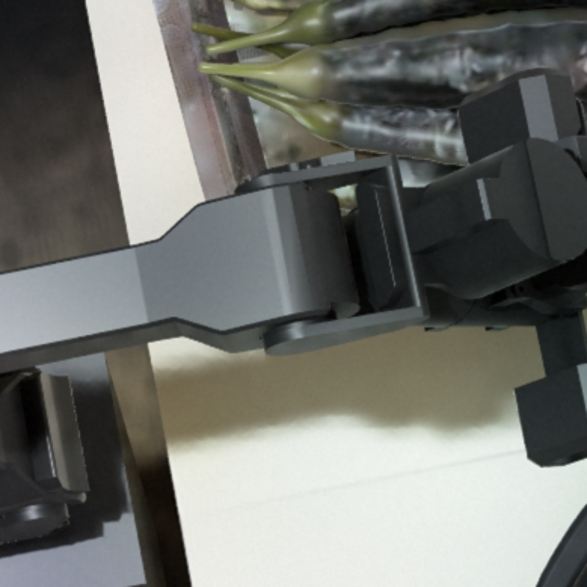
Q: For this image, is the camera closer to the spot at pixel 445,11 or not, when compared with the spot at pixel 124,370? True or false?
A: True
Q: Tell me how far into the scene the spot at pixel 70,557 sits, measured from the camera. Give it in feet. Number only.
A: 6.1
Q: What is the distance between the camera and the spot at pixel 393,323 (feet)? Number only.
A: 4.7
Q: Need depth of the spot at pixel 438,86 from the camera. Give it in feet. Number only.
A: 6.0
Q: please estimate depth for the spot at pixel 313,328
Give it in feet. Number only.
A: 4.7
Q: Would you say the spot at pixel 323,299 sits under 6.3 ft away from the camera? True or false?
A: True
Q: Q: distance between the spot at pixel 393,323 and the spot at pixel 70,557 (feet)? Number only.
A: 1.6
